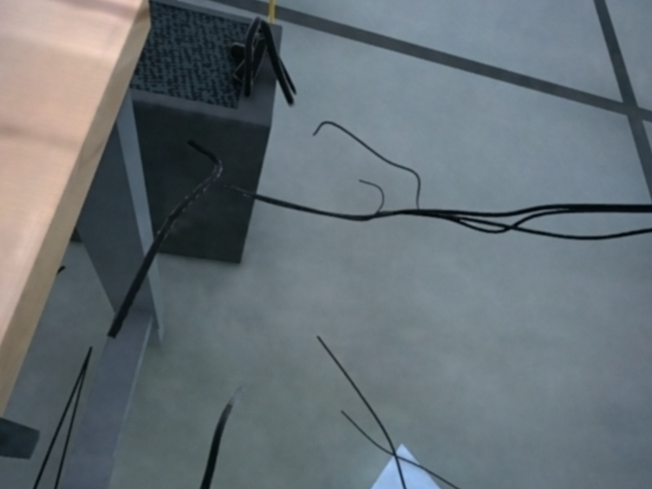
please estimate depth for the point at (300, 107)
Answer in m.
about 1.46 meters
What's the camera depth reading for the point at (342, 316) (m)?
about 1.18 meters
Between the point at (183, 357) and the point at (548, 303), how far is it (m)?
about 1.02 meters
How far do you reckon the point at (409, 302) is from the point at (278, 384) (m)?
about 0.41 meters
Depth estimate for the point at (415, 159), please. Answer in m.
about 1.48 meters
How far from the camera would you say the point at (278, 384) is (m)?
about 1.07 meters
